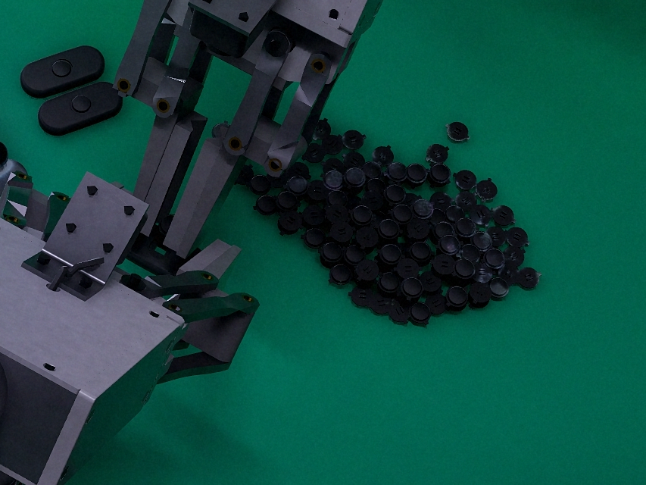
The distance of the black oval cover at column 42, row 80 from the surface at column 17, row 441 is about 13.2 inches.
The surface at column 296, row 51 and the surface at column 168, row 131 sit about 2.8 inches from each other.
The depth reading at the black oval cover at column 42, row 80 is 31.9 inches.
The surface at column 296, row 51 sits 25.2 inches from the camera.
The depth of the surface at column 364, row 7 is 24.3 inches.
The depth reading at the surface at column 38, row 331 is 20.8 inches.
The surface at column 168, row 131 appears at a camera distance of 26.4 inches.
